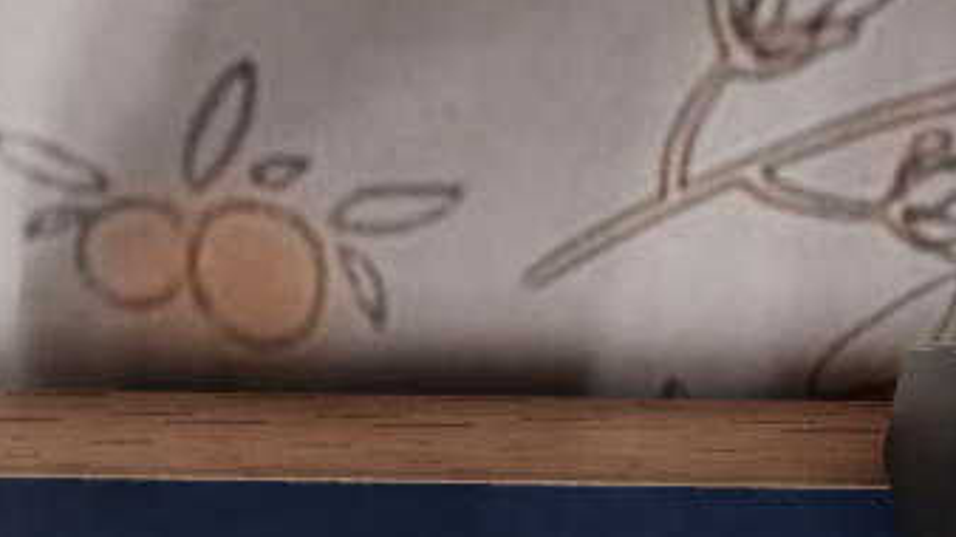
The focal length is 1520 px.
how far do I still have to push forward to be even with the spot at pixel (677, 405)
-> 0.3 in.
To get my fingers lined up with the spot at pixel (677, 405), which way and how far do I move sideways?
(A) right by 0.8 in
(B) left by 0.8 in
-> (A) right by 0.8 in
